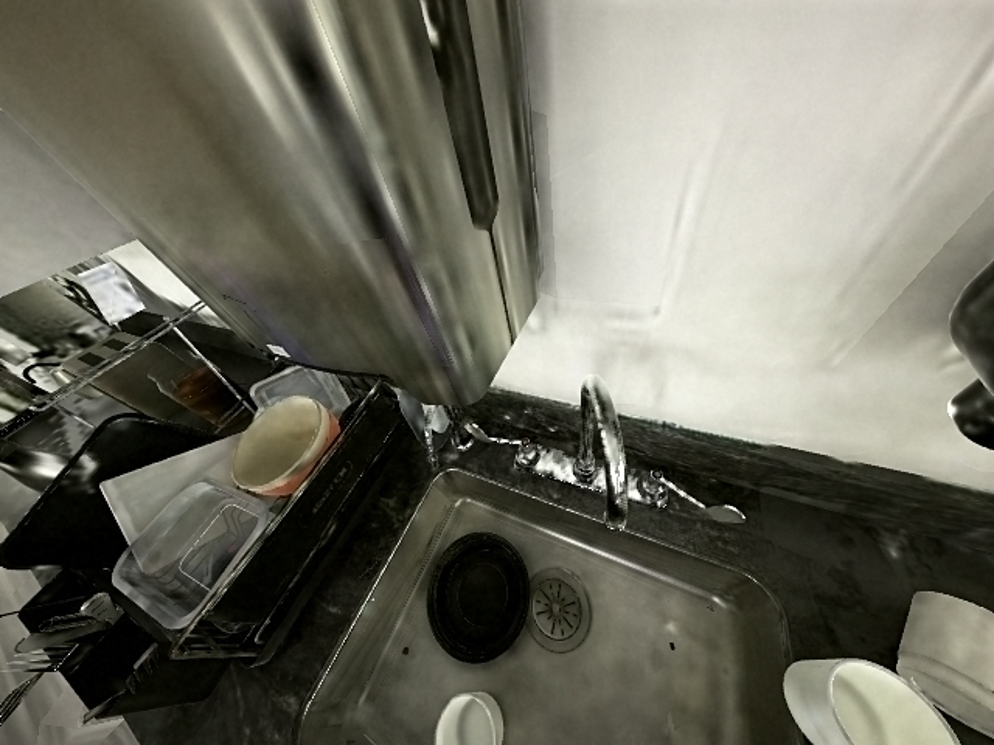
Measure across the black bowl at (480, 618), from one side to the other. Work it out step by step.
Real size ≈ 18.3 cm
Opposite edges: (427, 592), (529, 603)
Size in the image = √((529 − 427)² + (603 − 592)²) = 103 px
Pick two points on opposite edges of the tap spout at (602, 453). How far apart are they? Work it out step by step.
Real size ≈ 14.6 cm
Opposite edges: (591, 374), (614, 533)
Size in the image = √((614 − 591)² + (533 − 374)²) = 161 px
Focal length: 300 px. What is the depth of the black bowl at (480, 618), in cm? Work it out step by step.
Depth = focal length × real size / size in the image = 300 × 18.3 / 103 = 53.3 cm
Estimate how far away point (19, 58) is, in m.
0.132
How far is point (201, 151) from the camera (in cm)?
13.6
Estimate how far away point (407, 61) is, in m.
0.125
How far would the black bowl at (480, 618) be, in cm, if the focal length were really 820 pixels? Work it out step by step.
Depth = focal length × real size / size in the image = 820 × 18.3 / 103 = 145.7 cm
